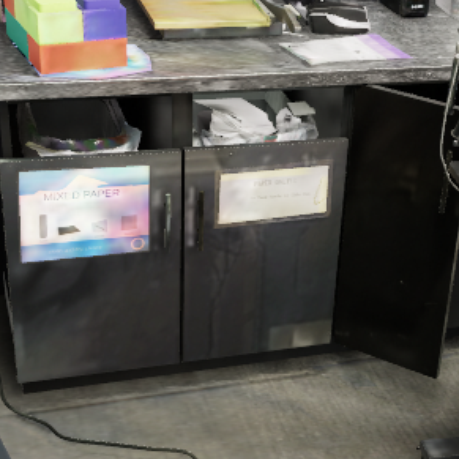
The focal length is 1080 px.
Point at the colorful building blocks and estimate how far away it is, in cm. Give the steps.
Pixel: (54, 62)
Opposite edges: (28, 52), (127, 58)
Span in pixels = sqrt((127 - 28)^2 + (58 - 52)^2) = 99 px
Physical span: about 20.9 cm
Distance from the camera = focal length * physical span / span in pixels = 1080 * 20.9 / 99 = 228.0 cm
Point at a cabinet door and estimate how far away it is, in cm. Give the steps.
Pixel: (89, 207)
Opposite edges: (8, 271), (179, 259)
Span in pixels = sqrt((179 - 8)^2 + (271 - 259)^2) = 171 px
Physical span: about 39.6 cm
Distance from the camera = focal length * physical span / span in pixels = 1080 * 39.6 / 171 = 250.1 cm
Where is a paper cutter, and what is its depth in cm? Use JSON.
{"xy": [191, 0], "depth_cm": 269.3}
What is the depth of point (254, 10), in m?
2.667
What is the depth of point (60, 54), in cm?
230.4
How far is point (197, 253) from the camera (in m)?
2.623
